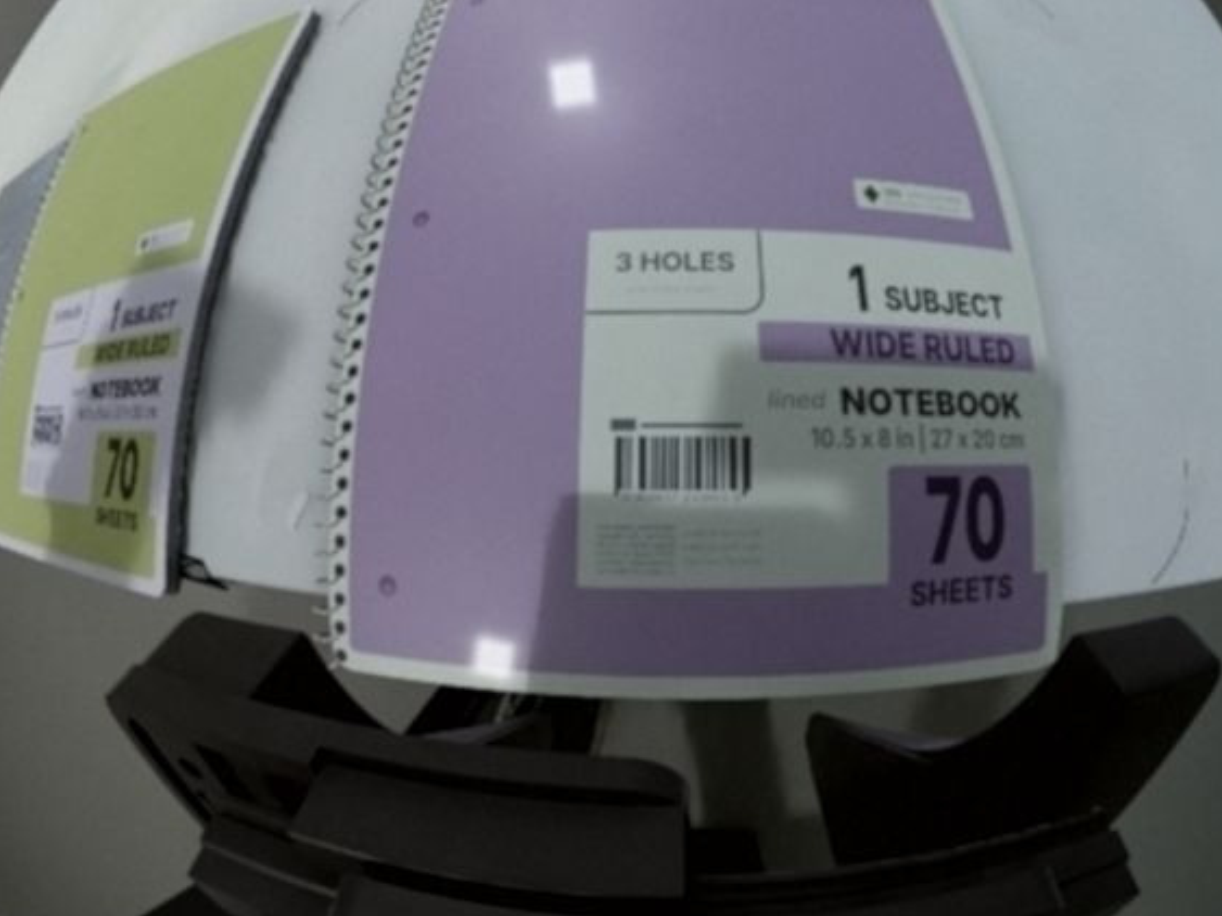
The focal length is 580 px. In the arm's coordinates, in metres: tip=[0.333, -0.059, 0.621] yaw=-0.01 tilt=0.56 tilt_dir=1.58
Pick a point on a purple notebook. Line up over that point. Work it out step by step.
Purple notebook: at (600, 433)
Where the gripper would land: (679, 572)
Error right in the picture: about -0.021 m
Error up in the picture: about 0.080 m
Picture right, in the arm's axes = (cos(yaw), sin(yaw)) = (cos(-0.01), sin(-0.01)) = (1.000, -0.010)
Picture up, in the arm's axes = (-sin(yaw), cos(yaw)) = (0.010, 1.000)
Move = error right * picture right + error up * picture up = -0.021 * (1.000, -0.010) + 0.080 * (0.010, 1.000) = (-0.020, 0.080) m
New position = tip + move = (0.333, -0.059) + (-0.020, 0.080) = (0.313, 0.021) m
Distance to move = sqrt((-0.020)^2 + 0.080^2) = 0.082 m
Lined up to begin with (within 0.02 m)? 0.082 >= 0.02, so no
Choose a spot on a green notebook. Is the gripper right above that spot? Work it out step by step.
Green notebook: at (105, 307)
Where the gripper would land: (679, 572)
Error right in the picture: about -0.239 m
Error up in the picture: about 0.135 m
Picture right, in the arm's axes = (cos(yaw), sin(yaw)) = (cos(-0.01), sin(-0.01)) = (1.000, -0.010)
Picture up, in the arm's axes = (-sin(yaw), cos(yaw)) = (0.010, 1.000)
Move = error right * picture right + error up * picture up = -0.239 * (1.000, -0.010) + 0.135 * (0.010, 1.000) = (-0.238, 0.137) m
New position = tip + move = (0.333, -0.059) + (-0.238, 0.137) = (0.095, 0.078) m
Distance to move = sqrt((-0.238)^2 + 0.137^2) = 0.275 m
Lined up (within 0.02 m)? 0.275 >= 0.02, so no
